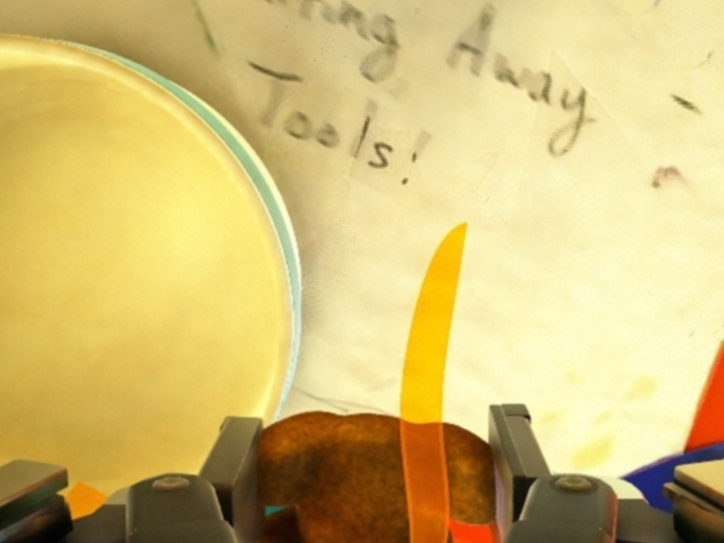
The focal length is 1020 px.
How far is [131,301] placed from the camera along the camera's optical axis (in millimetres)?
281

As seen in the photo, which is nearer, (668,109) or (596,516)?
(596,516)

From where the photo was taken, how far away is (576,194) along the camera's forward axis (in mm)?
277

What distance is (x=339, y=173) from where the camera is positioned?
279 millimetres

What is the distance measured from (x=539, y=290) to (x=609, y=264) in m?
0.02

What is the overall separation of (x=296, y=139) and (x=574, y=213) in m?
0.08

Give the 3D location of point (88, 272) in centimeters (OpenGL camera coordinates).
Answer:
(-7.4, 0.0, -28.0)

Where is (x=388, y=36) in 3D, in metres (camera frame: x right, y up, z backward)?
(0.007, 0.063, -0.273)

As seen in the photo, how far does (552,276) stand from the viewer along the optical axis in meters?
0.28

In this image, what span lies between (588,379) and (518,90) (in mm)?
83

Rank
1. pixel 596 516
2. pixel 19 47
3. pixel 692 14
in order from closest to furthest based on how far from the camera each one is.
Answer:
pixel 596 516
pixel 19 47
pixel 692 14

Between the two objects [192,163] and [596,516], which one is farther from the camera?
[192,163]

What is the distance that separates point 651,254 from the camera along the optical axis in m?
0.28

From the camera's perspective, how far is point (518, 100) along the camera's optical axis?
275mm

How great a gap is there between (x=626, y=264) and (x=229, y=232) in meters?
0.11

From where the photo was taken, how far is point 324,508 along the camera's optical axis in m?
0.18

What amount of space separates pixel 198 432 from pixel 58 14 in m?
0.12

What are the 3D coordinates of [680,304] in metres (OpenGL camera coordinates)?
(0.089, -0.009, -0.282)

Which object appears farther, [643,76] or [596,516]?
[643,76]

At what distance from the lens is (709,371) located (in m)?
0.29

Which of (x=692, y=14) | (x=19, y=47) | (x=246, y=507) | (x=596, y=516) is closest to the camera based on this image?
(x=596, y=516)

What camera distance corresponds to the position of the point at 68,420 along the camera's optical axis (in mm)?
287

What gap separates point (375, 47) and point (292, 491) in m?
0.14
